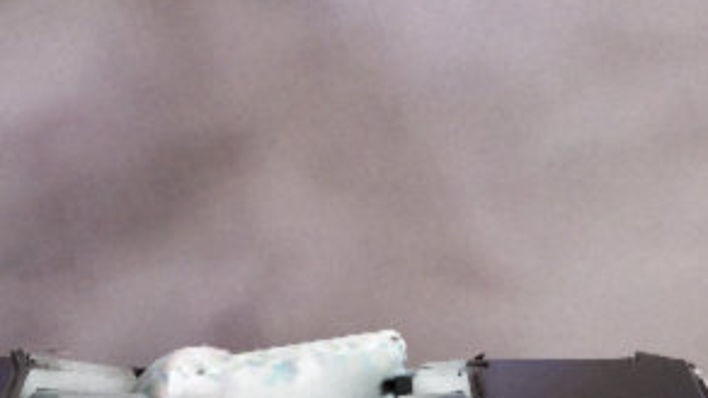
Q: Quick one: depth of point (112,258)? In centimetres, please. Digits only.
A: 11.6
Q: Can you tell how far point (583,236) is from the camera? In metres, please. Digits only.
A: 0.121
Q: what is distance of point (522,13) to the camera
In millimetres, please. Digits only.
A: 113
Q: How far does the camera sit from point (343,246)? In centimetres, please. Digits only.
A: 11.9
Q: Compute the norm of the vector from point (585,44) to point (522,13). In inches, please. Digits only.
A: 0.2
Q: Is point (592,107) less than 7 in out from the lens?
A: Yes
